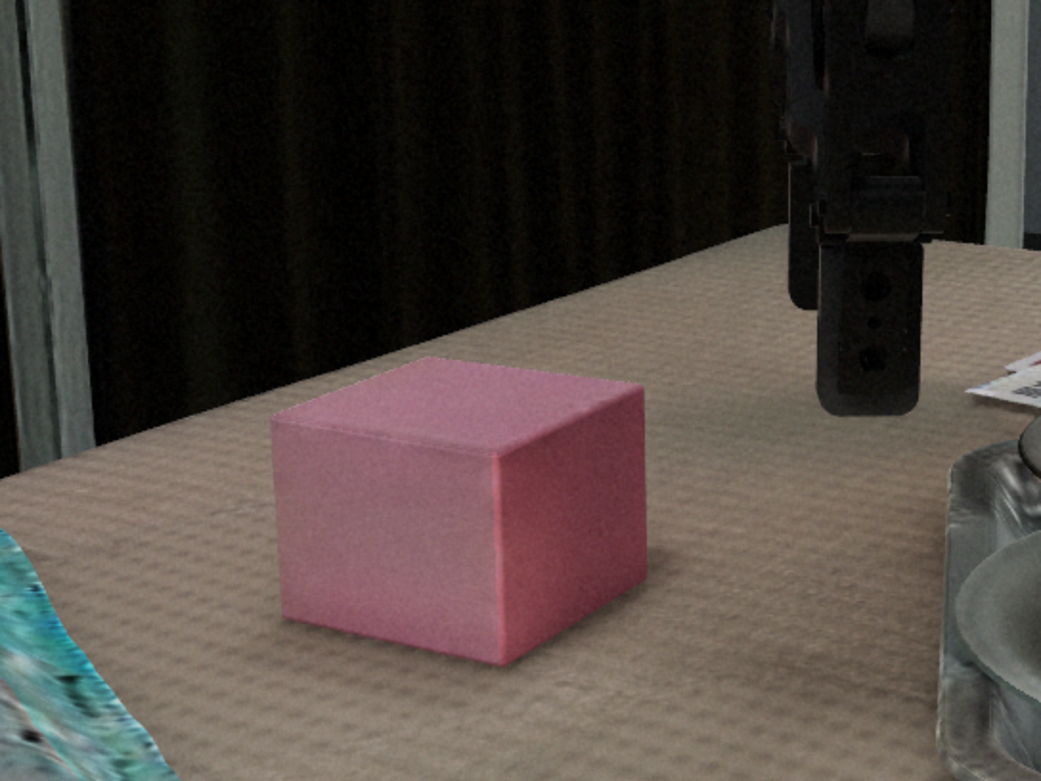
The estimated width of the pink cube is 9.8 centimetres.
